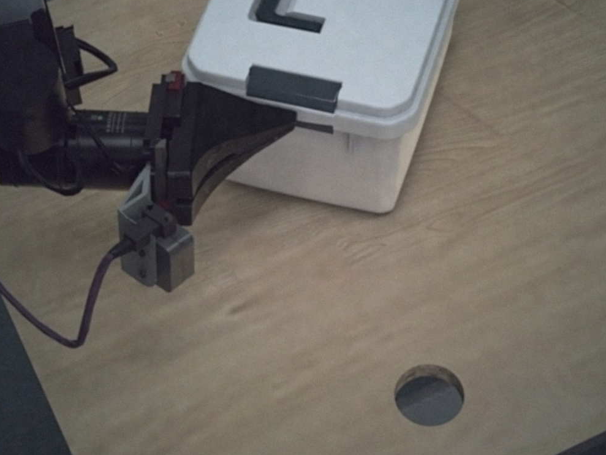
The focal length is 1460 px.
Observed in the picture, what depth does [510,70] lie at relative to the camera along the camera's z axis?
4.130 feet

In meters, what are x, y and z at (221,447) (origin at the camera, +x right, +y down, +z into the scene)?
(-0.058, 0.158, 1.046)

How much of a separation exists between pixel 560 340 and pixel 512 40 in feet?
1.02

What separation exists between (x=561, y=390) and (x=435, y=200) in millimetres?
196

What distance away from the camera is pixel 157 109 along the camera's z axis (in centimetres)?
101.0

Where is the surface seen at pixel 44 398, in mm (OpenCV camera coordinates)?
(-315, 209, 1782)

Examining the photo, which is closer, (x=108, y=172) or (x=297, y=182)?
(x=108, y=172)

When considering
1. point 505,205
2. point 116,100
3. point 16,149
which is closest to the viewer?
point 16,149

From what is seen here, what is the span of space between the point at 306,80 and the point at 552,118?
0.858ft

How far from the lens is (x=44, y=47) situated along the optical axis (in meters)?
0.95

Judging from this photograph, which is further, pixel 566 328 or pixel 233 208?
pixel 233 208

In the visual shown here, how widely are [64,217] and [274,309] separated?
7.62 inches

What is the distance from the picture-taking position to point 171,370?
1086mm

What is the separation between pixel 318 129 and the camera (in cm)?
107.6

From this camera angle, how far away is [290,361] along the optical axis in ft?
3.57

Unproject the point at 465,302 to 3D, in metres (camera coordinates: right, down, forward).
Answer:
(0.124, 0.057, 1.116)

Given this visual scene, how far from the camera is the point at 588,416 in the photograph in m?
1.05

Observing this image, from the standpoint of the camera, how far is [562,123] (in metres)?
1.22

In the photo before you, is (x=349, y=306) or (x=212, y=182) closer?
(x=212, y=182)

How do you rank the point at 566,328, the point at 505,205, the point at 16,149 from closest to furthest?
1. the point at 16,149
2. the point at 566,328
3. the point at 505,205

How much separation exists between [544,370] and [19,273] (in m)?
0.41

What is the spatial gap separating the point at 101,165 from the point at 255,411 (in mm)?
212

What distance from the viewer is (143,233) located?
944 mm
